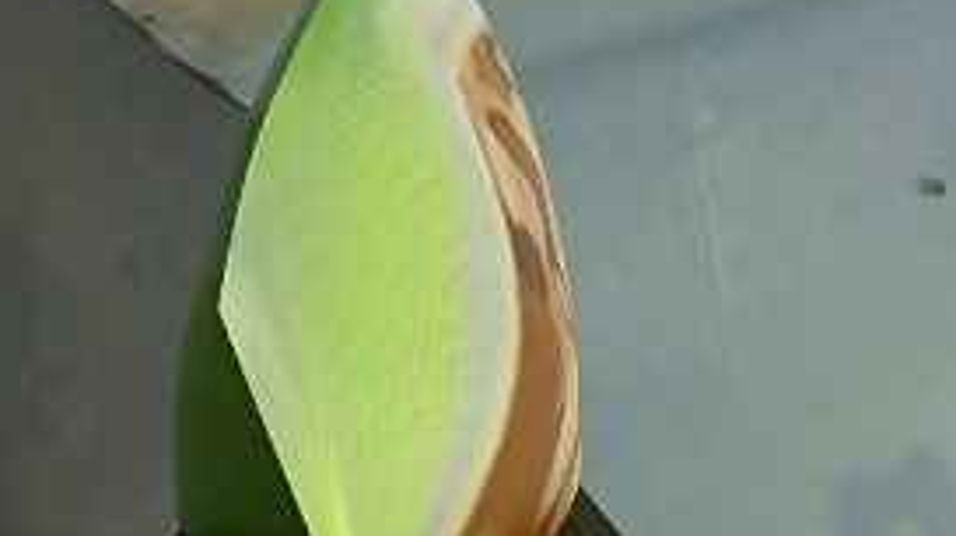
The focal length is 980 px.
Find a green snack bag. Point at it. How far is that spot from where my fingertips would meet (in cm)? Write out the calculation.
Where the fingertips would meet: at (392, 527), depth ≈ 9.5 cm
Green snack bag: at (442, 296), depth ≈ 6.1 cm
Forward = object depth − fingertip depth = 6.1 − 9.5 = -3.4 cm
Right of the fingertips ≈ 0.4 cm
Down from the fingertips ≈ -2.8 cm
Distance = √(forward² + right² + down²) = √((-3.4)² + 0.4² + (-2.8)²) = 4.4 cm
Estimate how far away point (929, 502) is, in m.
0.370
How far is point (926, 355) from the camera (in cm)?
40.4
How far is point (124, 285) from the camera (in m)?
0.433
